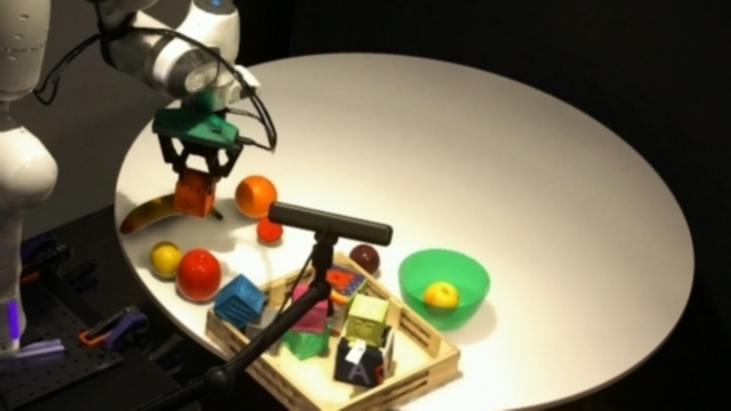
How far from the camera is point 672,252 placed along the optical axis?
4540mm

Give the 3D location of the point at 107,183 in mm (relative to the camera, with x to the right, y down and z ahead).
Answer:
(-551, -48, 5601)

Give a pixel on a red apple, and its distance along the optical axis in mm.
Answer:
(193,274), 4240 mm

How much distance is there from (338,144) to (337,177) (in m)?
0.099

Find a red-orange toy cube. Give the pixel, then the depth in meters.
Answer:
(187, 199), 4.274 meters

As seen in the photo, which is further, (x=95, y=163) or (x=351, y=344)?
(x=95, y=163)

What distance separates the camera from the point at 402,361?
13.825ft

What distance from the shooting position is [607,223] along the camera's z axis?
180.53 inches

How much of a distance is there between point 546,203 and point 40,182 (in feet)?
3.814

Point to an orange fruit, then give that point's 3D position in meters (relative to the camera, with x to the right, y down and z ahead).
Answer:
(256, 199), at (-0.185, -0.011, 4.430)

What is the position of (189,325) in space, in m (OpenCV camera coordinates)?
(-0.285, 0.195, 4.227)

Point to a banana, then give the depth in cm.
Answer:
(166, 203), 442.2 cm

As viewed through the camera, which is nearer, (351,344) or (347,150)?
(351,344)

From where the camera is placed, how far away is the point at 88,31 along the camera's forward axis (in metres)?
5.300

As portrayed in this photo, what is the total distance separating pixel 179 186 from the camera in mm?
4264

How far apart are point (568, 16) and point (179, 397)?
67.10 inches

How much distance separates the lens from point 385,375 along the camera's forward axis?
4.129 m

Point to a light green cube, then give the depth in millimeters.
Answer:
(369, 329), 4096 millimeters

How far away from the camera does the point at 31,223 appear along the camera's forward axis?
549.8 cm

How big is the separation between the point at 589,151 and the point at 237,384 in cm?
95.0

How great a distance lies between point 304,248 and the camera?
4425 mm

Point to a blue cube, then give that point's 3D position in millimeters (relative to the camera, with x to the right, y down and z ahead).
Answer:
[244, 304], at (-190, 156, 4139)

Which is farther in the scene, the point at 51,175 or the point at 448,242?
the point at 448,242
